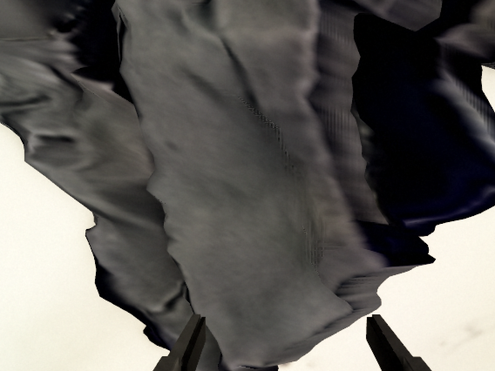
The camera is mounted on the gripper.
The sideways and vertical offset from the gripper's axis to point (117, 223) is 14.1 cm to the left and 2.6 cm up.
The planar move that aligns the end effector with point (309, 349) is 2.9 cm to the right and 9.8 cm down.
